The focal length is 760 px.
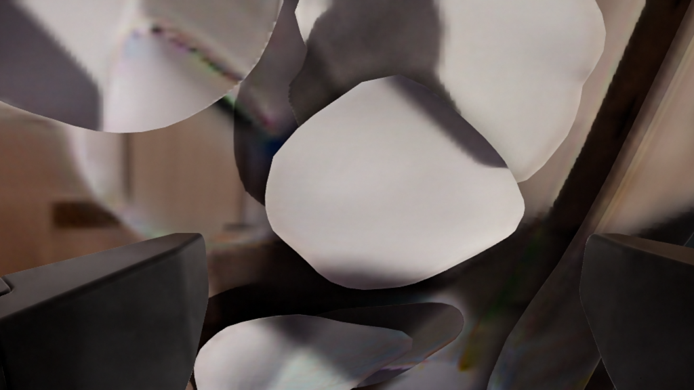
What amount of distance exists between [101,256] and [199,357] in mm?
75

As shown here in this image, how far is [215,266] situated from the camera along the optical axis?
0.14 meters

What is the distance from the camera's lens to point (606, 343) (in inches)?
3.88

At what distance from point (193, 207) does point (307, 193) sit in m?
0.02

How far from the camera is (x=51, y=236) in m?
0.14

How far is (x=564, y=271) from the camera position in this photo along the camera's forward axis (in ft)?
0.48

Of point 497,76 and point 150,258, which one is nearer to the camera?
point 150,258

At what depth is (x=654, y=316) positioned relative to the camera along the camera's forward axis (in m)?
0.09

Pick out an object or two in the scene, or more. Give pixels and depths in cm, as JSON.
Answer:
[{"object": "thin white disc", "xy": [334, 197], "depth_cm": 12.4}]

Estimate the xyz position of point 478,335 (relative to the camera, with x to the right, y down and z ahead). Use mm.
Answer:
(28, 30, 166)

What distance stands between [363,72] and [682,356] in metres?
0.06

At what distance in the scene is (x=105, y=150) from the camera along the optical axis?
125mm

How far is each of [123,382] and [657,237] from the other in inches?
4.04

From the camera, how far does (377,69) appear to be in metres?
0.12

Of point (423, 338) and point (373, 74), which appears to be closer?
point (373, 74)

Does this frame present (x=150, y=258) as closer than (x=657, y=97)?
Yes

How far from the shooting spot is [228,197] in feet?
0.44

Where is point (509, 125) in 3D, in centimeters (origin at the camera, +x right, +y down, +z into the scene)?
(2.6, -1.1, 12.3)
